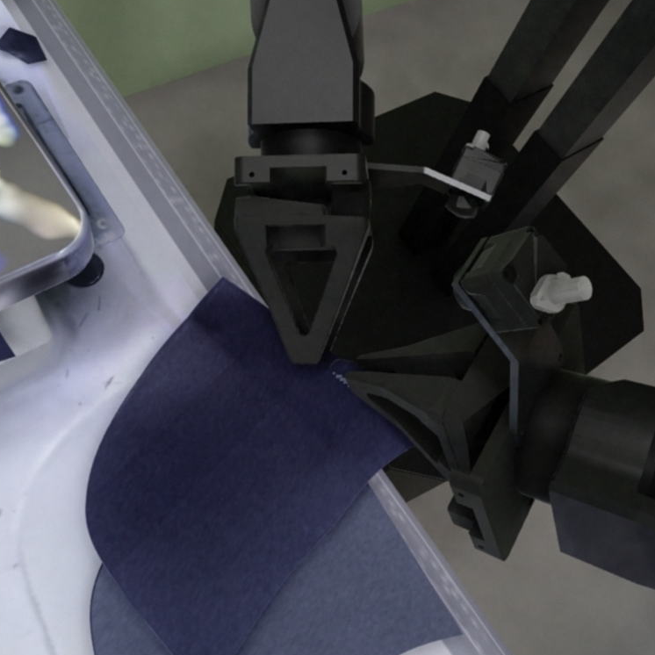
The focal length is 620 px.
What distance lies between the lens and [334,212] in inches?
12.65

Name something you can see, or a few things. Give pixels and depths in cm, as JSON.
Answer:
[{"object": "dark fabric scrap", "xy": [11, 41], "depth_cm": 44.6}]

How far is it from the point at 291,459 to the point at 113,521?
0.099 m

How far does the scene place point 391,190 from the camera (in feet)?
3.664

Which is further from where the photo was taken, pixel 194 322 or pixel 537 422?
pixel 194 322

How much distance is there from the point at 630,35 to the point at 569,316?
475 mm

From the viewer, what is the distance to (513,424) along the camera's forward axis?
9.33 inches

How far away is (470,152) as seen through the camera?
0.330 m

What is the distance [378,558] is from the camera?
1.129 ft

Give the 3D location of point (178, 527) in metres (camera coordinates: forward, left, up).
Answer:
(0.326, 0.078, -0.105)

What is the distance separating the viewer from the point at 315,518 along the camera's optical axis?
34.2 cm

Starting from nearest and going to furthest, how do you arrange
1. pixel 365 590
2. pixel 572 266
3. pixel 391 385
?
1. pixel 391 385
2. pixel 365 590
3. pixel 572 266

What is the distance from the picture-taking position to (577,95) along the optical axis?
68.1 centimetres

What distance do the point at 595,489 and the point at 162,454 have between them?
22.5 centimetres

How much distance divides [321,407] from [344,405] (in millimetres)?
14

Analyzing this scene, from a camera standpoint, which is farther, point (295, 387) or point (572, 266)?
point (572, 266)

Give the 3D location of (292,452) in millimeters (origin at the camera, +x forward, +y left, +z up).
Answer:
(352, 20, -71)

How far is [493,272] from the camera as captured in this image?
0.198 metres
